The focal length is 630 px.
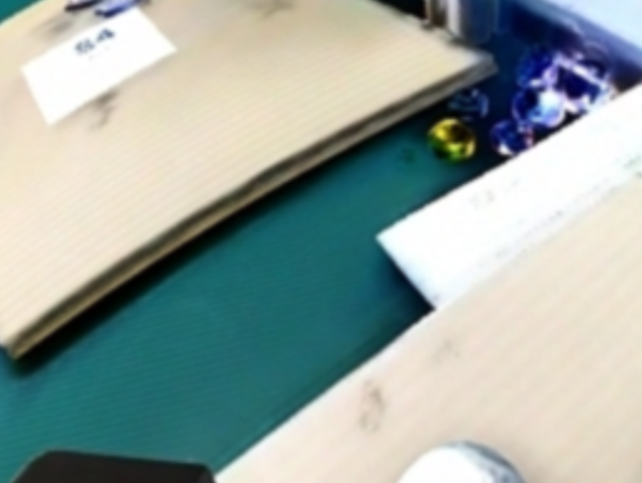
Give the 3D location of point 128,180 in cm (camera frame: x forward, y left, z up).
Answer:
(30.5, 9.6, 3.2)

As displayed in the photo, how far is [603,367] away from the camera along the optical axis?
0.618ft

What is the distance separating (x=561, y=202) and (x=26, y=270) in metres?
0.241

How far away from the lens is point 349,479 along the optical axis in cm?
18.5

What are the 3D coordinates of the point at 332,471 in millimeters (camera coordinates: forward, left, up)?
(188, -2, -72)

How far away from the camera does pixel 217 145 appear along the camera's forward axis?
12.12 inches

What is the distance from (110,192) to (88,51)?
174mm

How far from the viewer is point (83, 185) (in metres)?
0.311

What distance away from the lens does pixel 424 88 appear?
0.312 metres

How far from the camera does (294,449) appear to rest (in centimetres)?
19.6

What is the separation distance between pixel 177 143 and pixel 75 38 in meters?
0.199

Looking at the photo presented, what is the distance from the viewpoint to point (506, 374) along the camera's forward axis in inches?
7.67

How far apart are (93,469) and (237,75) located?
322mm

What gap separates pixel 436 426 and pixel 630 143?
0.520 feet

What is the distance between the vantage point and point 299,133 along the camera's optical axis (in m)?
0.302

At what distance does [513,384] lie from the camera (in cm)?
19.2

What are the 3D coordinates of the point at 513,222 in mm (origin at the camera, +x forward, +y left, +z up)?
(238, -75, 8)
